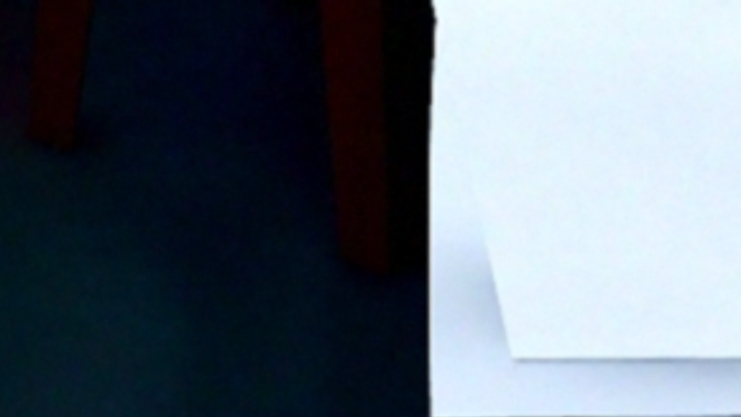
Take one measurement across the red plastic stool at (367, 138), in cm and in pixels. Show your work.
True size ≈ 6.2 cm
Edge pixels: (332, 138), (423, 138)
Size in the image = 423 - 332 = 91 px
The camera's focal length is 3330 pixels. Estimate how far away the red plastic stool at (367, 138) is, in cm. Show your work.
Distance = focal length * true size / size in the image = 3330 * 6.2 / 91 = 226.9 cm
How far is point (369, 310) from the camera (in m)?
2.230
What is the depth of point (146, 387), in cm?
214.3
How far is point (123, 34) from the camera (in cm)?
252.6
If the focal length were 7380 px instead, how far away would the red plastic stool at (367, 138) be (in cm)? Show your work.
Distance = focal length * true size / size in the image = 7380 * 6.2 / 91 = 502.8 cm
